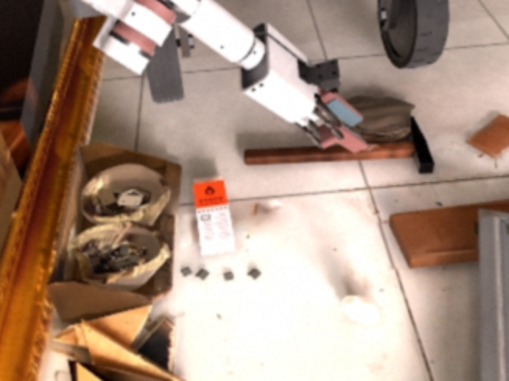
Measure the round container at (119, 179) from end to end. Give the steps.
Actual size ≈ 10.5 cm
Edge pixels: (82, 194), (169, 194)
Size in the image = 169 − 82 = 87 px
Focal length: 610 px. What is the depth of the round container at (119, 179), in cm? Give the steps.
Distance from the camera = focal length × actual size / size in the image = 610 × 10.5 / 87 = 73.6 cm
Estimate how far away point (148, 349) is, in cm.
61.3
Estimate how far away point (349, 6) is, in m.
1.11
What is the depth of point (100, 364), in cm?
59.7
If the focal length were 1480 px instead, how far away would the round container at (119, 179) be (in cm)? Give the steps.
Distance from the camera = focal length × actual size / size in the image = 1480 × 10.5 / 87 = 178.6 cm
